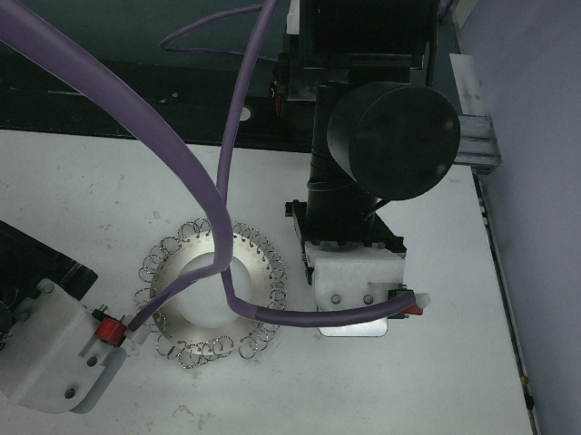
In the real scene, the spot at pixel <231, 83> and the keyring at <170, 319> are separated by thirty-four centimetres, point to point.
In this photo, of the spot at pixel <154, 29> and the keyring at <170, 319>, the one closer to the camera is the keyring at <170, 319>.
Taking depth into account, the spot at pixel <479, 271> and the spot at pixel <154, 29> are sixty centimetres apart.
